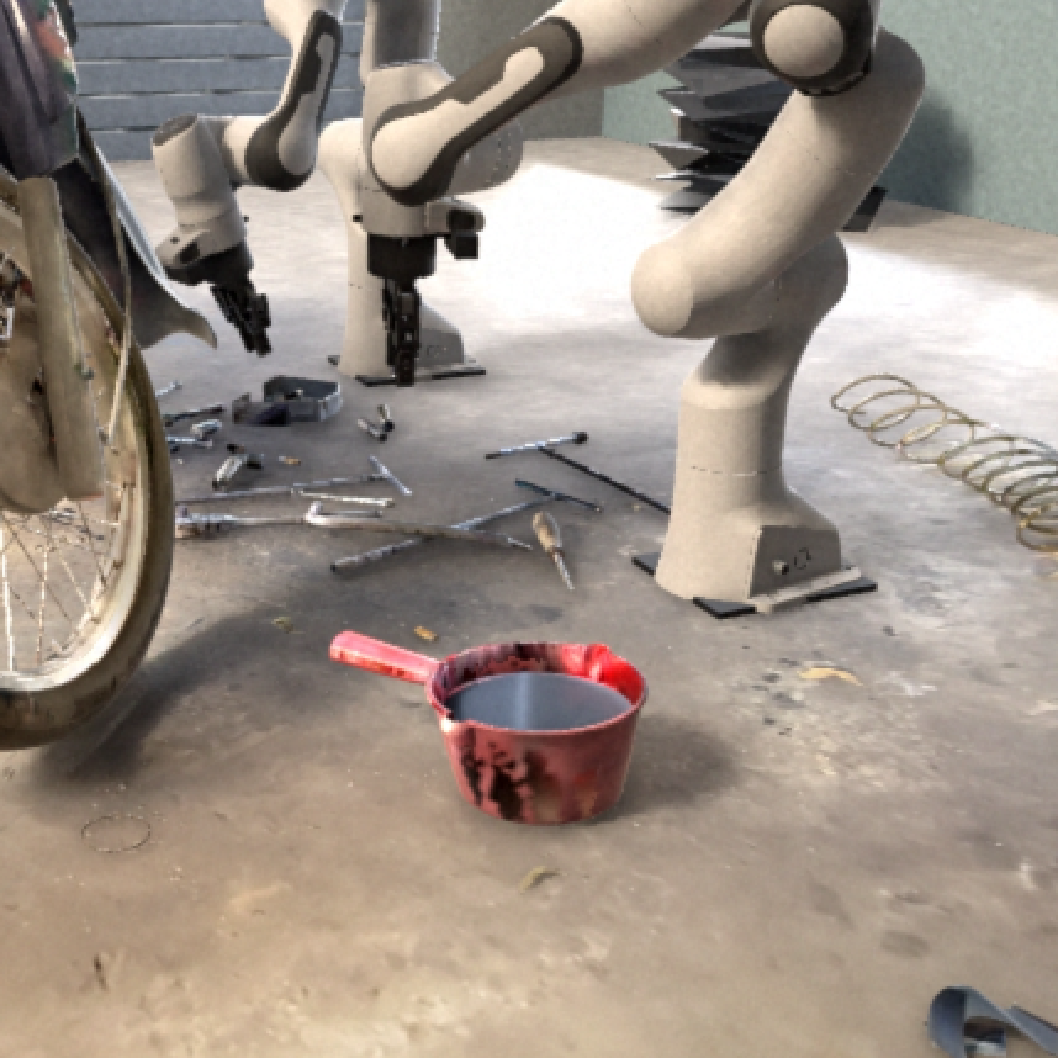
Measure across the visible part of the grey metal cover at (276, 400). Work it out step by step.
Real span: about 15.4 cm
Edges: (234, 400), (342, 400)
Span in pixels = 342 - 234 = 108 px
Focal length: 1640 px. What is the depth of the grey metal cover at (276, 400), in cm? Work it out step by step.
Depth = focal length * real span / span in pixels = 1640 * 15.4 / 108 = 233.9 cm
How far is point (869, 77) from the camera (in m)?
1.45
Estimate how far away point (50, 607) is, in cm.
169.0
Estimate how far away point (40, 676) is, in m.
1.36
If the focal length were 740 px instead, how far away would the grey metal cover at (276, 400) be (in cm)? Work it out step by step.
Depth = focal length * real span / span in pixels = 740 * 15.4 / 108 = 105.5 cm
